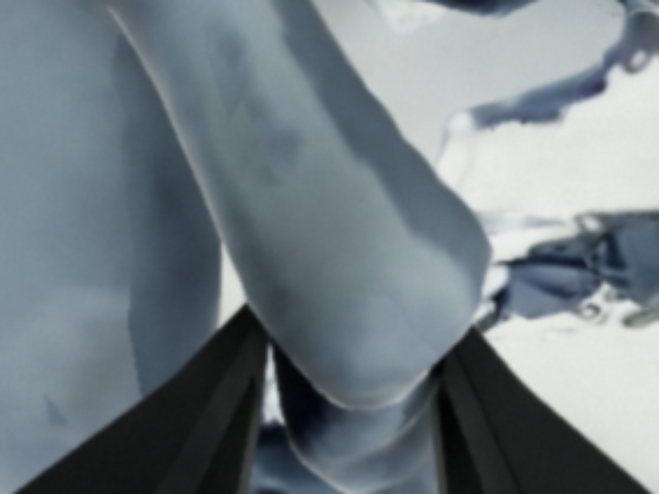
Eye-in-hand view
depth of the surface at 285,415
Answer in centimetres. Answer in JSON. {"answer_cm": 10.4}
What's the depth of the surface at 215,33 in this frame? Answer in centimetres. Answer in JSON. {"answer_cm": 6.4}
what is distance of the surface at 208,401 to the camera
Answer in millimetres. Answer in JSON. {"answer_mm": 78}
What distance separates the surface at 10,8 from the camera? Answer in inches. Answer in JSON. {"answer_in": 5.1}
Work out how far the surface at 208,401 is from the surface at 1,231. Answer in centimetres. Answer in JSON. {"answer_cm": 8.8}
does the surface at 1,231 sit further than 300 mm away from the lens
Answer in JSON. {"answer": false}
